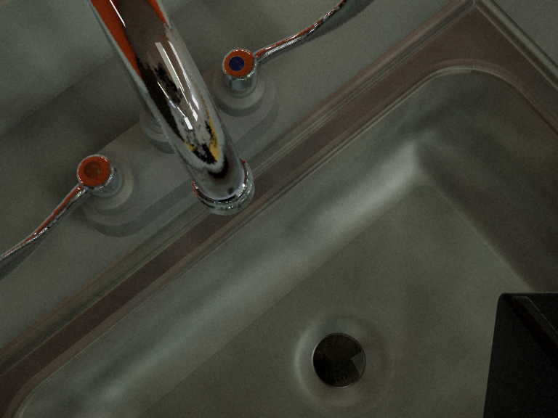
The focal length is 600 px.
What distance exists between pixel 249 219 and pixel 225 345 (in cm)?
14.1

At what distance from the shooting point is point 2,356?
1.223 ft

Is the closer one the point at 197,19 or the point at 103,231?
the point at 103,231

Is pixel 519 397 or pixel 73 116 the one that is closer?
pixel 519 397

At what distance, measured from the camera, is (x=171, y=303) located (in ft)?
1.44

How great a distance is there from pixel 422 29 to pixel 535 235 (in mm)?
198

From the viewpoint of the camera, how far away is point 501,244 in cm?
50.8

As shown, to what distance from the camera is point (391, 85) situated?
418 mm

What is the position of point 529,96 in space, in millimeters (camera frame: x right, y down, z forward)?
(173, -78, 417)

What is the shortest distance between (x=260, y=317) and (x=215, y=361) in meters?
0.05

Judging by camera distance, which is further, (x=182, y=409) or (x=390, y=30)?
(x=182, y=409)

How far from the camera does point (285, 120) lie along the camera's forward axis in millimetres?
412

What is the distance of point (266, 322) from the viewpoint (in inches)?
19.44

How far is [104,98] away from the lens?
414mm

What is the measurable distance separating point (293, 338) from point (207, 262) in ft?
0.41

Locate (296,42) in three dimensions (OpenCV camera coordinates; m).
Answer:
(0.010, -0.099, 0.356)

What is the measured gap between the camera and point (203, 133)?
17.4cm
